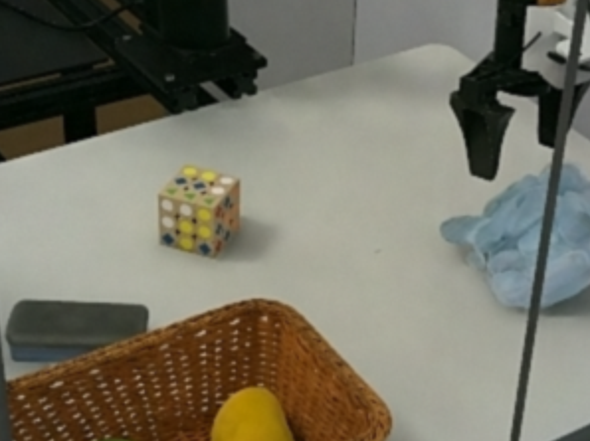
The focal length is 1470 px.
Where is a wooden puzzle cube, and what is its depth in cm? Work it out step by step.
Position in the image: (200, 228)
Opposite edges: (188, 251), (209, 170)
Span in pixels = sqrt((209 - 188)^2 + (251 - 170)^2) = 84 px
Real span ≈ 7.7 cm
Distance = focal length * real span / span in pixels = 1470 * 7.7 / 84 = 134.8 cm
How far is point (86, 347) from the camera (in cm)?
120.5
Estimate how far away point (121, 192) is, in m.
1.424
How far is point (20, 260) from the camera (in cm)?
132.8
